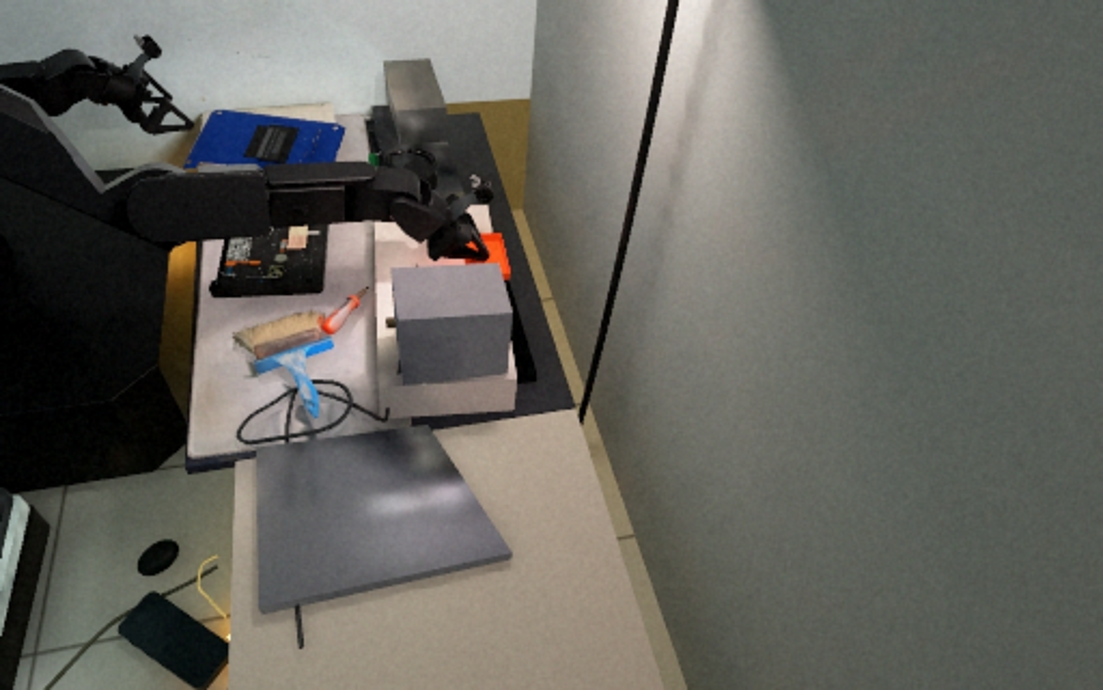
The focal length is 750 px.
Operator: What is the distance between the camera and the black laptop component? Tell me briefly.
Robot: It's 4.8 ft away.
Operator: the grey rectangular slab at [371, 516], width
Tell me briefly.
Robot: Looks like 0.9 ft.
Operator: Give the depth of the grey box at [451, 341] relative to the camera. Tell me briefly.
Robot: The grey box at [451, 341] sits about 3.3 ft away.
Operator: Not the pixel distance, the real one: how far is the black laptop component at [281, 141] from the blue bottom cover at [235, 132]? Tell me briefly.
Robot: Around 0.3 ft.
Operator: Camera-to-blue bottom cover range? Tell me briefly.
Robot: Close to 4.8 ft.
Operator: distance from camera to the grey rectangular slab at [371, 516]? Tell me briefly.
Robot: Depth: 3.2 ft.
